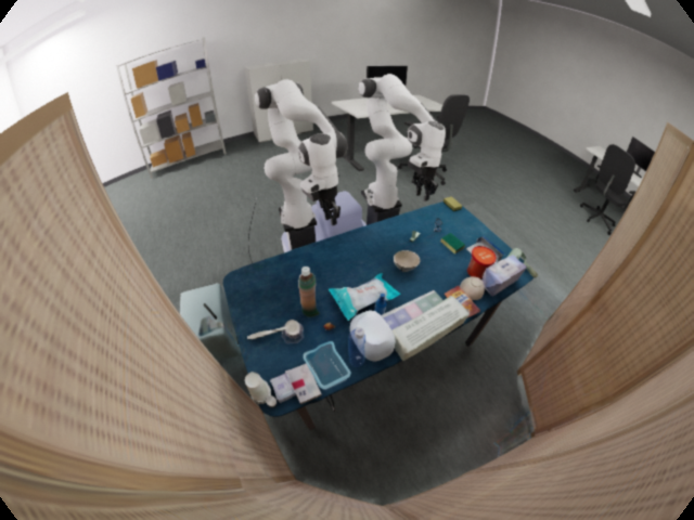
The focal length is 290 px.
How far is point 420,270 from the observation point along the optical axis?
128.2 cm

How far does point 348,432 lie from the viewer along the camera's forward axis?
143.8cm

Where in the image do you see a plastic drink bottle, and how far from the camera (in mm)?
(307, 309), 1068 mm

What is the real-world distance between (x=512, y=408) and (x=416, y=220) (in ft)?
4.432

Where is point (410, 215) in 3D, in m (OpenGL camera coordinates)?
(0.352, 0.250, -1.567)

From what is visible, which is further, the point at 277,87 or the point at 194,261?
the point at 194,261

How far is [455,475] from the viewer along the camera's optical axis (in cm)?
122.5

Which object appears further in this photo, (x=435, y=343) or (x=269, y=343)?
(x=435, y=343)

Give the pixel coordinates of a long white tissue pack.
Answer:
(411, 337)

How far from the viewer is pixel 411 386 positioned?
1.635 meters

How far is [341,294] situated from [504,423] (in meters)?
1.362

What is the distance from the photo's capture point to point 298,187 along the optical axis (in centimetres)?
131.6

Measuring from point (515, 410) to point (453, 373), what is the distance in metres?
0.505

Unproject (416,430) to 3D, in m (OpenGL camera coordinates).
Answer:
(0.403, -0.984, -1.435)

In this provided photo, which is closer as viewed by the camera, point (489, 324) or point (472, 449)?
point (472, 449)

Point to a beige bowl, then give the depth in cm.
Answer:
(411, 259), 129.9 cm

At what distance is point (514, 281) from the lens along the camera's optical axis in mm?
1203

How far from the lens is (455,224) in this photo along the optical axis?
1516 mm

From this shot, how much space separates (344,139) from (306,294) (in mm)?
573

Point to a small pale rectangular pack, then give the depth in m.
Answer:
[282, 390], 0.865 m

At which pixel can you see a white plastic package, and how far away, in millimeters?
(365, 293), 1121 millimeters

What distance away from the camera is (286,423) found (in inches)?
57.80

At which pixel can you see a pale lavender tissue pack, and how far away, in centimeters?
[502,275], 112.4 centimeters
